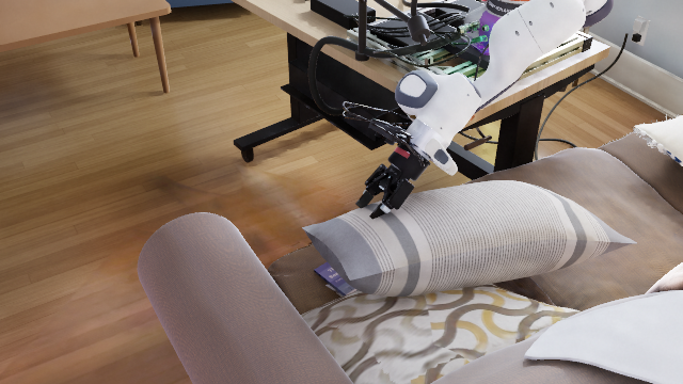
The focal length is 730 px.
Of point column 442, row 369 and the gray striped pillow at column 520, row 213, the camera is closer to point column 442, row 369.
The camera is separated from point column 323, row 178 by 2.82 meters.
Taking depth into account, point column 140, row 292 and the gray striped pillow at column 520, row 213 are 1.36 meters apart.
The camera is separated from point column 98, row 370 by 2.09 meters.
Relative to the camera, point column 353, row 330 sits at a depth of 1.39 meters.
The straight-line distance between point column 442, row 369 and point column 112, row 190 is 1.87 meters.
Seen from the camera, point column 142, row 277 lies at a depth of 1.45 meters.
